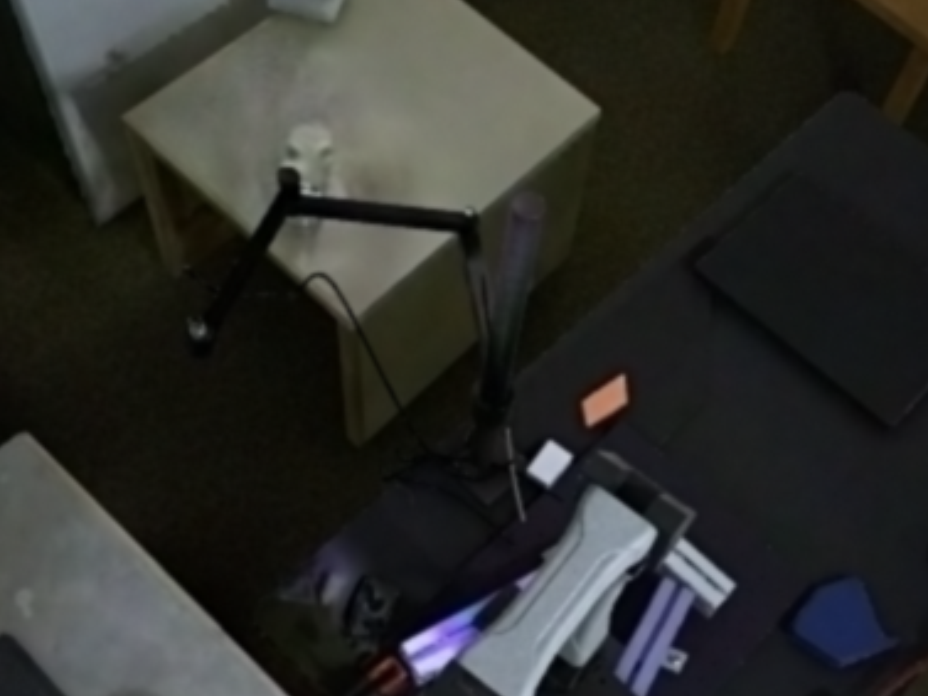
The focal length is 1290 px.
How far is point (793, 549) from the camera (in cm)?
158.9
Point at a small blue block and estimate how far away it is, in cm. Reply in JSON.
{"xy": [845, 608], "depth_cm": 153.5}
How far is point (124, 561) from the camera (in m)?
1.440
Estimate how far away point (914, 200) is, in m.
1.899
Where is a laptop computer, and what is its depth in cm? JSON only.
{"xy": [803, 269], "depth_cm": 177.6}
